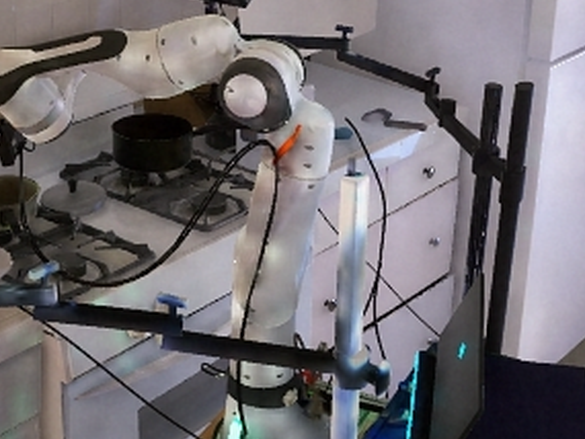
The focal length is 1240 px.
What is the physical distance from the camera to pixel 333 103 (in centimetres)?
336.3

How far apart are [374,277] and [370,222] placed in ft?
0.573

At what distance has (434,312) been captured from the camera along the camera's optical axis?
140.32 inches

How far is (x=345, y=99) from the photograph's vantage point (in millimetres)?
3397

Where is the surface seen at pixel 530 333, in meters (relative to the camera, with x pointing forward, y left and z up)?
(3.579, -0.687, -0.328)

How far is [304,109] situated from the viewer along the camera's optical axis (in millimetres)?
1945

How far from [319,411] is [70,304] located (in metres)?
0.675

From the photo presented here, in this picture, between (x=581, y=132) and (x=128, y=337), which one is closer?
(x=128, y=337)

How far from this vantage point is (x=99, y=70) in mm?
1965

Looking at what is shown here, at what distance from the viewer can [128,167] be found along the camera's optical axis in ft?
9.338

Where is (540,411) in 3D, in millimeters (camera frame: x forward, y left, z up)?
(2005, -400, -308)

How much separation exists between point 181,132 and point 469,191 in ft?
3.039

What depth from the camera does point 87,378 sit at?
2.368 m

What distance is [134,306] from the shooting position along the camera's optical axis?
7.938 ft

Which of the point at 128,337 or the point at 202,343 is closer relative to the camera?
the point at 202,343

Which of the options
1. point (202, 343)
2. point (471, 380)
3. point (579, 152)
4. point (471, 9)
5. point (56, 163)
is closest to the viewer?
point (202, 343)

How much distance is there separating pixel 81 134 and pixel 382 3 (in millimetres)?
982
